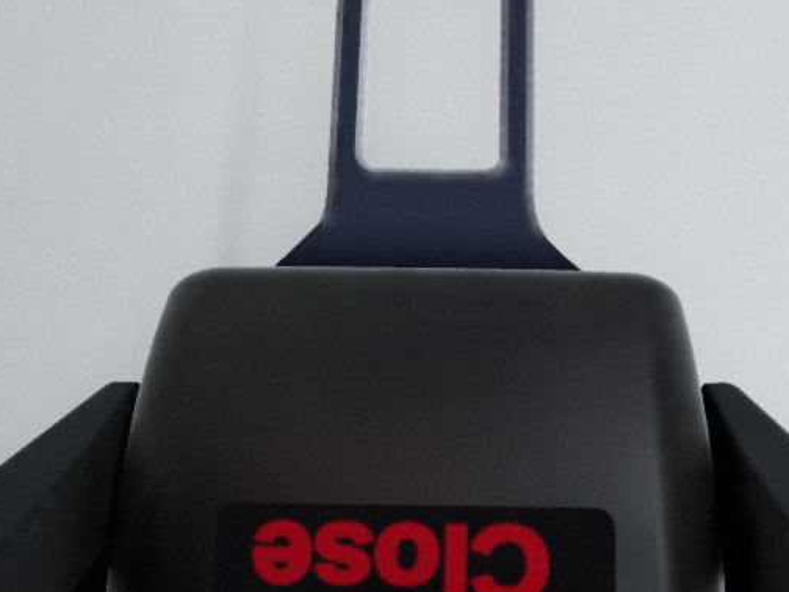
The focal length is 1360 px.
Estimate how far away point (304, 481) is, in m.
0.104
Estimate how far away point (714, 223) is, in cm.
19.9
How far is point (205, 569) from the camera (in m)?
0.102
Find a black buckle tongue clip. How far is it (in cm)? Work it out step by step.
Pixel: (503, 475)
Endpoints: (148, 353), (693, 353)
Span in the image = 693 - 148 = 545 px
Physical span ≈ 4.5 cm
Distance from the camera = focal length * physical span / span in the image = 1360 * 4.5 / 545 = 11.2 cm
